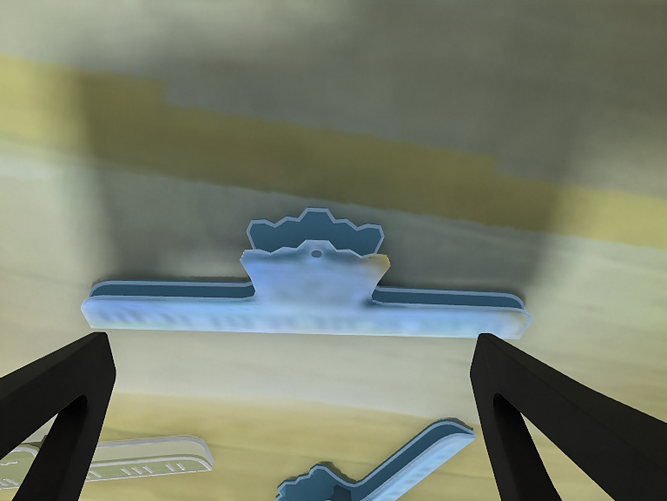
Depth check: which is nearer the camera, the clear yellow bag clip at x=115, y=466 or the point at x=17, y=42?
the point at x=17, y=42

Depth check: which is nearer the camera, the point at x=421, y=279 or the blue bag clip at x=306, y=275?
the blue bag clip at x=306, y=275

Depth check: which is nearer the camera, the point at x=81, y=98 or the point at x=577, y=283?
the point at x=81, y=98

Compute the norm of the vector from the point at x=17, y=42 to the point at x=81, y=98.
0.7 inches

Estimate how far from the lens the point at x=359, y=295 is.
5.6 inches

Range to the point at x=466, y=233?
5.8 inches

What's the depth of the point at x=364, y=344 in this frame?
6.6 inches

